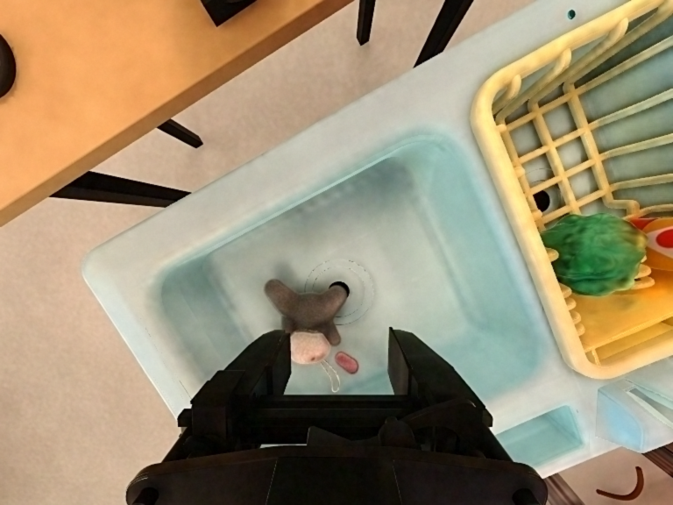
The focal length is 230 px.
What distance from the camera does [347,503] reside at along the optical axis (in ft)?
0.147

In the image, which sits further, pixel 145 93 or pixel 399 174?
pixel 145 93

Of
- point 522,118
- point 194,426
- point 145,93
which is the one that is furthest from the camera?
point 145,93

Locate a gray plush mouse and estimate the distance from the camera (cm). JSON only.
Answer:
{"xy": [320, 326], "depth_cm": 17.3}

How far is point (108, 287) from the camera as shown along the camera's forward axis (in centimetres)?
13.7

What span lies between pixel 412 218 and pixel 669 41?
0.510 feet

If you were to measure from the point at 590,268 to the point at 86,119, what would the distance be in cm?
43.1

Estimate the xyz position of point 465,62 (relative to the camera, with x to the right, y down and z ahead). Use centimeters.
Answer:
(6.7, -9.9, 11.9)

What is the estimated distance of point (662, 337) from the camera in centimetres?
13.3

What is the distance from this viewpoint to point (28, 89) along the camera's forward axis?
0.229 meters

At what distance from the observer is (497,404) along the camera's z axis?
0.145 meters

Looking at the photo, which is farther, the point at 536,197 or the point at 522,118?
the point at 536,197

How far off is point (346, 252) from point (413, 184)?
2.95 inches

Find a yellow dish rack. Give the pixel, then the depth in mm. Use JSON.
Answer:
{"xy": [612, 348], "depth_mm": 141}

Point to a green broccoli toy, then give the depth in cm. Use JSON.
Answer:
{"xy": [590, 256], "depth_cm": 12.4}

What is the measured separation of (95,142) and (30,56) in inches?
3.83

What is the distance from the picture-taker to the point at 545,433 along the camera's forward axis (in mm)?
163

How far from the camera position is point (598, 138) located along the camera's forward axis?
173 millimetres

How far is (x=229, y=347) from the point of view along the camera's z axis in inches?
6.95

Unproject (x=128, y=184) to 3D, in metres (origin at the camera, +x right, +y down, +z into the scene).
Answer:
(-0.386, -0.126, 0.423)
